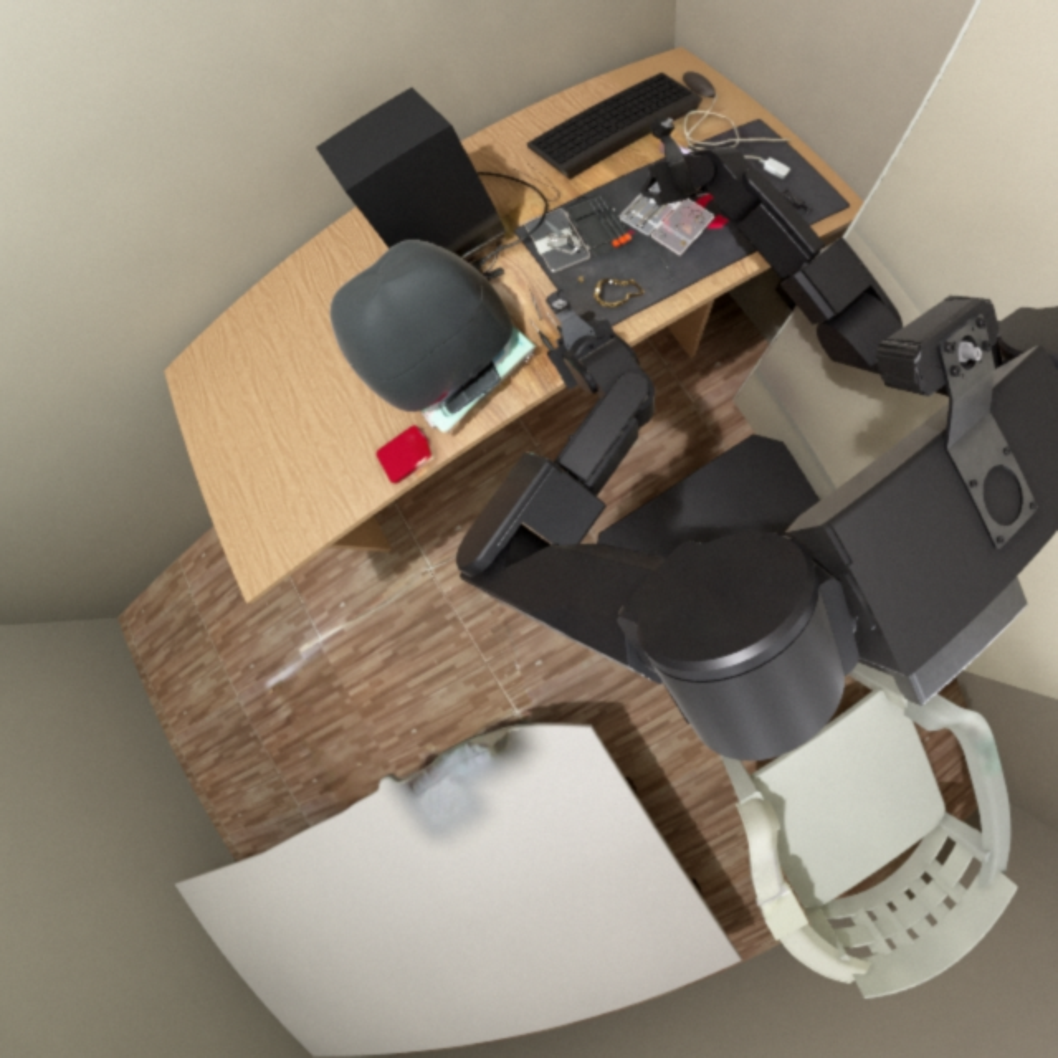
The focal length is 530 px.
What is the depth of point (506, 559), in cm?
57.8
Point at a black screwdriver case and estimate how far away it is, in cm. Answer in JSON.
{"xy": [581, 214], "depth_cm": 82.5}
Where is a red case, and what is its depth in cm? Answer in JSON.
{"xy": [400, 457], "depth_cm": 83.1}
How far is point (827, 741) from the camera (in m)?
1.015
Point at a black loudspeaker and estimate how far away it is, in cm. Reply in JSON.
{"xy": [404, 187], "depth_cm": 62.2}
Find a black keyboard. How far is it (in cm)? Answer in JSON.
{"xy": [592, 142], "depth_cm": 81.7}
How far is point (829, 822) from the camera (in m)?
0.994
